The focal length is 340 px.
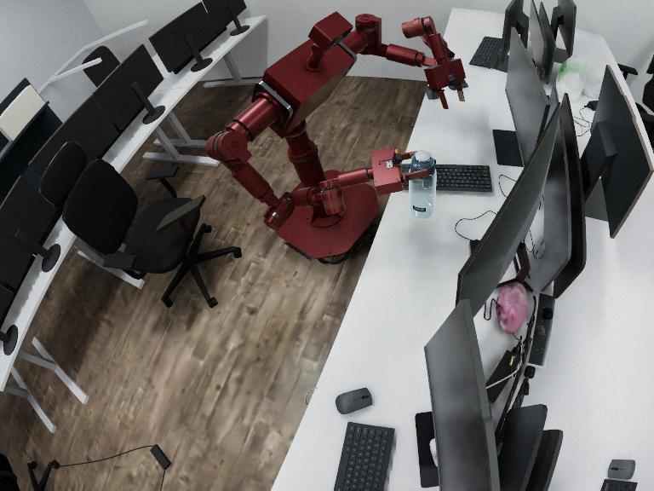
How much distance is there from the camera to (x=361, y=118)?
269.4 centimetres

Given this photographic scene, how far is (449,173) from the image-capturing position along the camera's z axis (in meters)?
1.232

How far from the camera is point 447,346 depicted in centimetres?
63.6

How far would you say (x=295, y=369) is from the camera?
176.7 cm

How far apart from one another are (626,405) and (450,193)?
97.8cm

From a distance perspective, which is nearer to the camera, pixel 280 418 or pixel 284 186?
pixel 280 418

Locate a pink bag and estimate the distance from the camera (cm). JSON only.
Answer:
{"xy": [517, 305], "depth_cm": 90.5}

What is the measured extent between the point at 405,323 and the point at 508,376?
353mm

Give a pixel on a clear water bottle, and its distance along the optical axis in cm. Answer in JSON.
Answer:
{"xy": [426, 199], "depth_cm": 101.3}

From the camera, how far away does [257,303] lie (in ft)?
6.652

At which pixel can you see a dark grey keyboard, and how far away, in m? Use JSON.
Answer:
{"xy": [467, 179], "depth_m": 1.197}

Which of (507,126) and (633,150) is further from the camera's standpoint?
(507,126)

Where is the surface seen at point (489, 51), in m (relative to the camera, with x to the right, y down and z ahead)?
(0.960, -1.147, 1.631)

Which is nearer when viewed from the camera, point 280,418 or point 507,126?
point 507,126

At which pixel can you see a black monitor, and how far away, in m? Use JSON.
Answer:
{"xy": [527, 124], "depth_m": 0.979}

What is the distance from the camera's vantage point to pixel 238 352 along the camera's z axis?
188.8cm

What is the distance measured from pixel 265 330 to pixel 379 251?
3.463 ft

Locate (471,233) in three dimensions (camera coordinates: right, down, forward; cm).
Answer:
(50.0, -4.3, 110.6)

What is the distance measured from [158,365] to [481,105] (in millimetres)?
2406

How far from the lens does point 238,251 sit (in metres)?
2.204

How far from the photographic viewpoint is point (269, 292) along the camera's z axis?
2.049 meters
